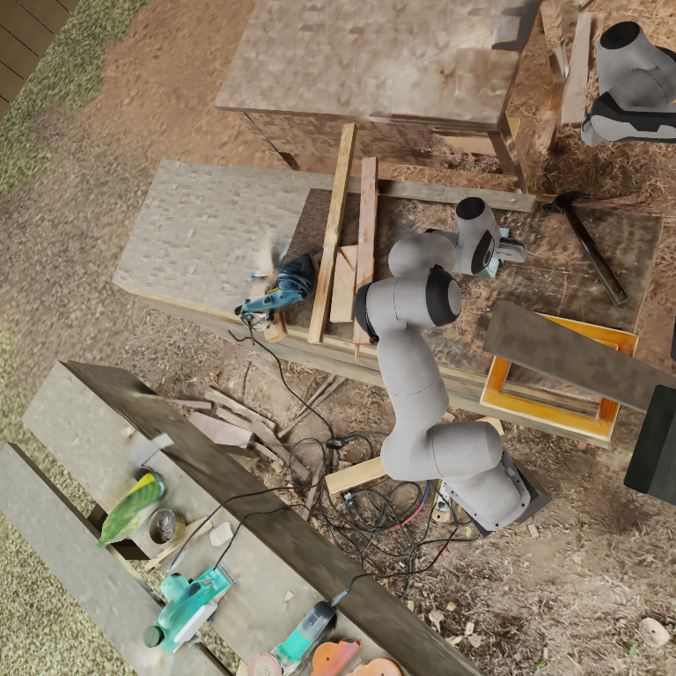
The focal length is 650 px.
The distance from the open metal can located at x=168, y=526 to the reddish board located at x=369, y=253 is one hundred four centimetres.
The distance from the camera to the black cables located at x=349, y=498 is two hundred sixty-three centimetres.
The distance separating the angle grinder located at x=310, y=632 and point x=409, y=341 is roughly ninety-four centimetres.
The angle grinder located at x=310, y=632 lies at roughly one hundred seventy-two centimetres from the camera.
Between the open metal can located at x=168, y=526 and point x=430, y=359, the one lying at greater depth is the open metal can located at x=168, y=526.
